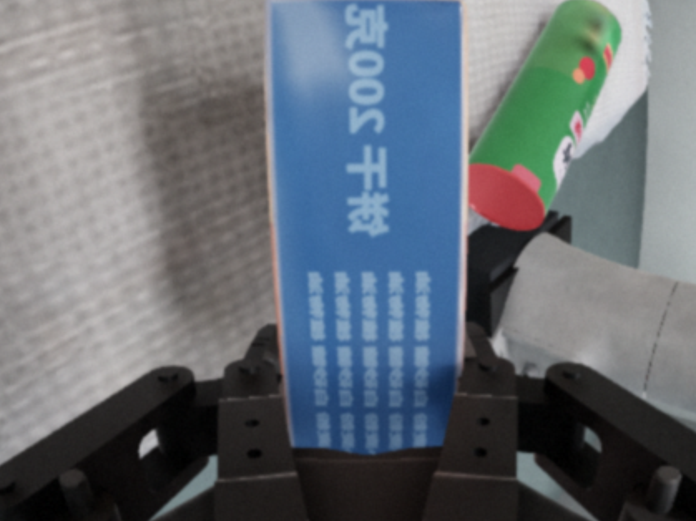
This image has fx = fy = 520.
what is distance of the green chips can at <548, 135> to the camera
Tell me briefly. 31.5 cm, roughly.
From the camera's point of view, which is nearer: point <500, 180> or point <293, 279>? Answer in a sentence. That would be point <293, 279>.
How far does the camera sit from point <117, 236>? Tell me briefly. Estimated at 19.5 cm.
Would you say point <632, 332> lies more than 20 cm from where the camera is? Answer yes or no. yes
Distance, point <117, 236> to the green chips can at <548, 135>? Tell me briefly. Around 26.5 cm, point to point.
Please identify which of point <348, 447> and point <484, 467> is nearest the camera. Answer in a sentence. Point <484, 467> is closer.
